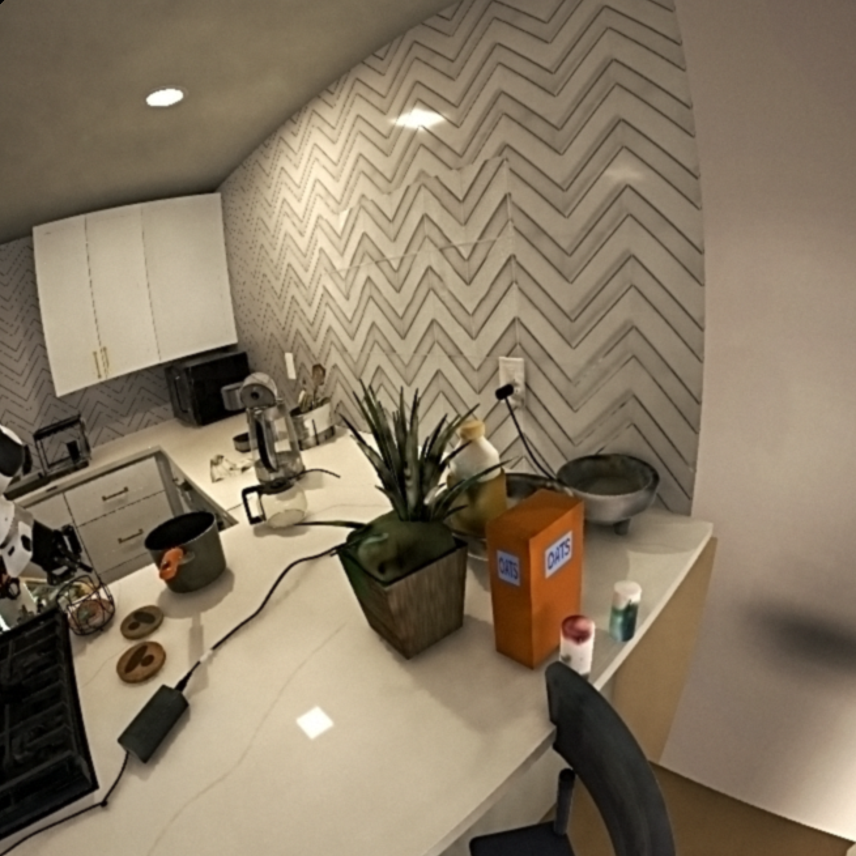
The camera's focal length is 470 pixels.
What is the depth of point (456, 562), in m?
0.641
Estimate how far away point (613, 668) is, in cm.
61.9
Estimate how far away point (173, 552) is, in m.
0.678
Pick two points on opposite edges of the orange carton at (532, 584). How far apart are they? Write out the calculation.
Real size ~ 24.2 cm
Edges: (530, 669), (535, 492)
Size in pixels = sqrt((535 - 530)**2 + (669 - 492)**2) = 177 px
